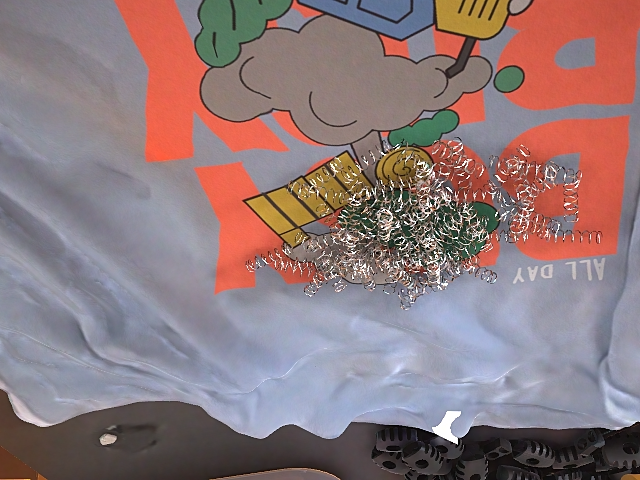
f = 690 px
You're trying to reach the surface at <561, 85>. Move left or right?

Right.

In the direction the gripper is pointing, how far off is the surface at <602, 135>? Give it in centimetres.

13.8 centimetres.

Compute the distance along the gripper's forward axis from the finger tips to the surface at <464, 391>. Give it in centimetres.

19.5 centimetres.

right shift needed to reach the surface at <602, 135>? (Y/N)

Y.

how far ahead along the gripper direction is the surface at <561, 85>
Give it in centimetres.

13.1 centimetres.

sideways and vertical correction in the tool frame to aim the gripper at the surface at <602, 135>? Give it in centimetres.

8.6 centimetres to the right, then 1.6 centimetres up.

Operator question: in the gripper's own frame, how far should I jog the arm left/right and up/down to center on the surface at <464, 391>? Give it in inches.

2.5 inches to the right, then 4.7 inches down.

